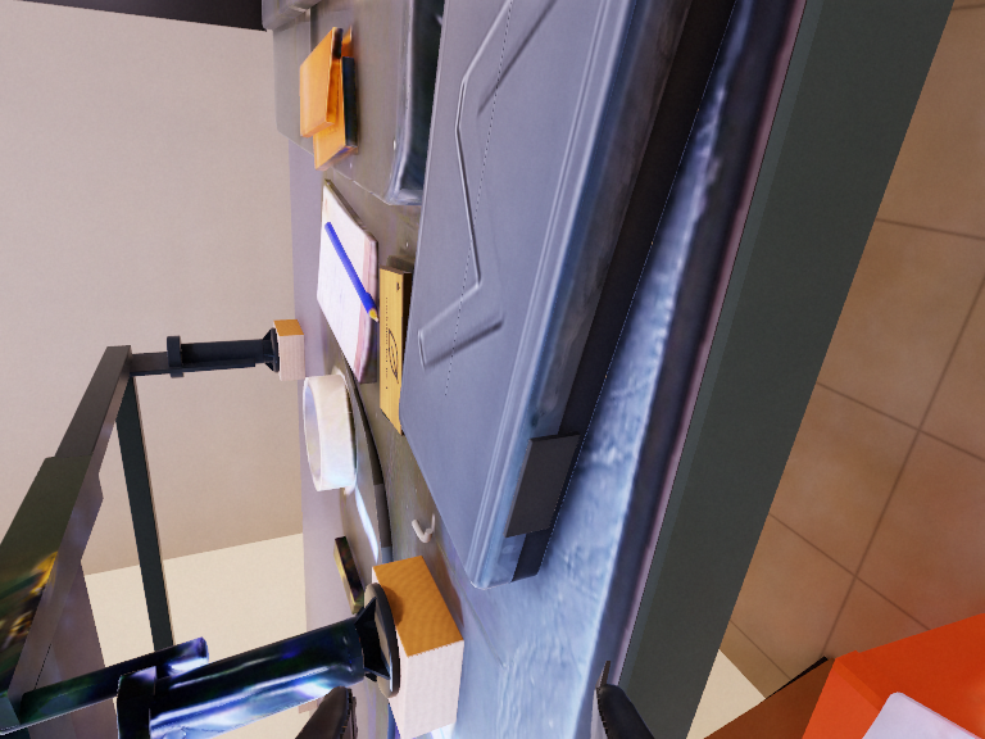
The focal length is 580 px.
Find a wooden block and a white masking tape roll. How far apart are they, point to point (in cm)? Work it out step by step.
Wooden block: at (421, 629), depth ≈ 25.5 cm
White masking tape roll: at (336, 430), depth ≈ 41.8 cm
Gap in the image plane ≈ 10.6 cm
Depth gap = 41.8 - 25.5 = 16.3 cm
Total distance = sqrt(gap in the image plane^2 + depth gap^2) = sqrt(10.6^2 + 16.3^2) = 19.4 cm
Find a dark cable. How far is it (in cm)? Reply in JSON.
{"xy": [376, 477], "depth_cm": 35.8}
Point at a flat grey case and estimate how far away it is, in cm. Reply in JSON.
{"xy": [511, 212], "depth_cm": 13.4}
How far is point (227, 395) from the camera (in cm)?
117.1
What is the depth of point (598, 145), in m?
0.105
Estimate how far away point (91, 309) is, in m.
1.012
